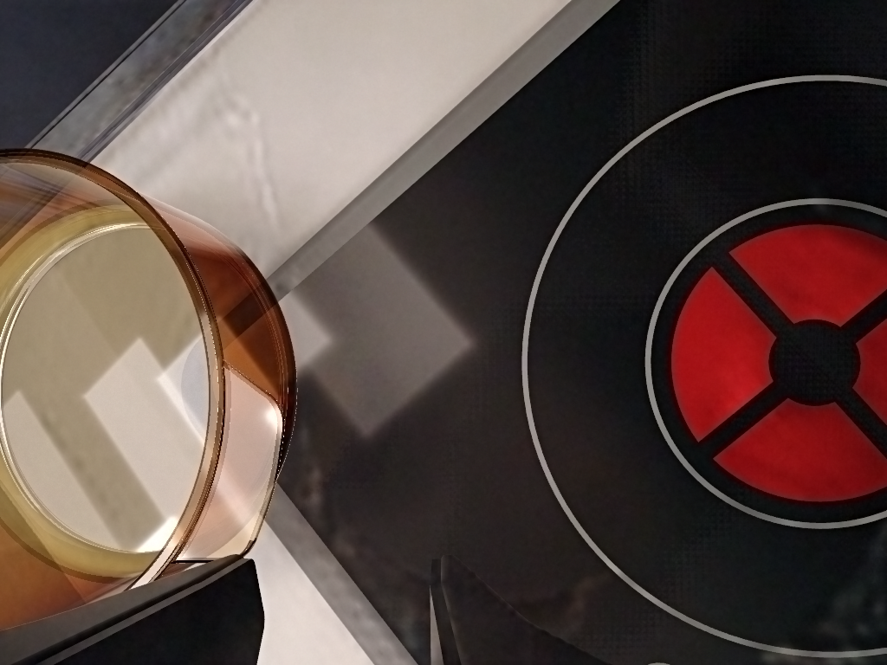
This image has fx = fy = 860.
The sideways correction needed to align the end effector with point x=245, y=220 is 3.1 centimetres left.
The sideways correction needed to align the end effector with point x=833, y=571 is 8.3 centimetres right.
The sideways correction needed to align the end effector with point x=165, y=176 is 5.0 centimetres left.
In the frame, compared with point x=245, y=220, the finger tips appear lower.
